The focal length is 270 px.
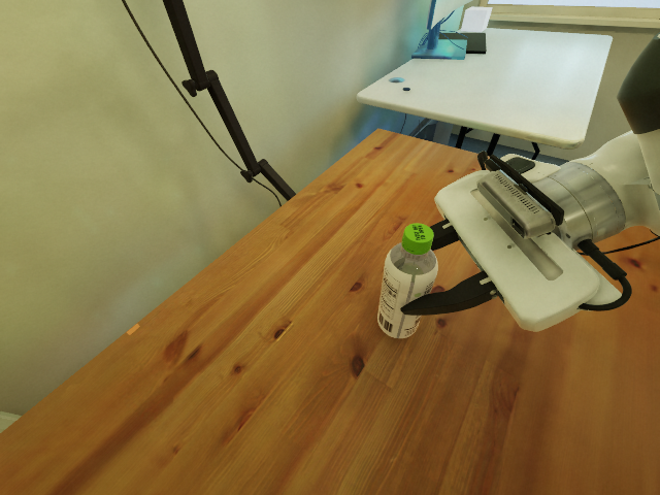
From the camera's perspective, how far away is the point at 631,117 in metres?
0.200

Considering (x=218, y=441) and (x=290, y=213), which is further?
(x=290, y=213)

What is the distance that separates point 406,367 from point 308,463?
17.9cm

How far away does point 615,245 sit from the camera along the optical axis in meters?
0.527

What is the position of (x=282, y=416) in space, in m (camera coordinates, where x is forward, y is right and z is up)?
(0.370, -0.065, -0.230)

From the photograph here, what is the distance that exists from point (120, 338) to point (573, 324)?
743 millimetres

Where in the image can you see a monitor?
(434, 45)

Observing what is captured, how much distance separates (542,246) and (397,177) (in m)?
0.483

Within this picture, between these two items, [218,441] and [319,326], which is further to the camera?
[319,326]

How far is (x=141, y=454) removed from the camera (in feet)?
1.153

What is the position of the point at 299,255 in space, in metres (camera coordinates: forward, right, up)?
(0.559, -0.063, -0.016)

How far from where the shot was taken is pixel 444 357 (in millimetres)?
408

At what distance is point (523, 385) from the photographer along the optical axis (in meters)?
0.378

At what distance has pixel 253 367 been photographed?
41.5cm

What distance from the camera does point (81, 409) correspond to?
39.0 centimetres

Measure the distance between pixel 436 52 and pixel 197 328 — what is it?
1566 mm

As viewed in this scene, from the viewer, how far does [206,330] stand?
461mm

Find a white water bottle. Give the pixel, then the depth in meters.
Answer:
(402, 276), 0.299 meters

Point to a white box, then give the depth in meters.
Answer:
[483,14], 1.512 meters

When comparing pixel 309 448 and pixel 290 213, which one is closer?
pixel 309 448
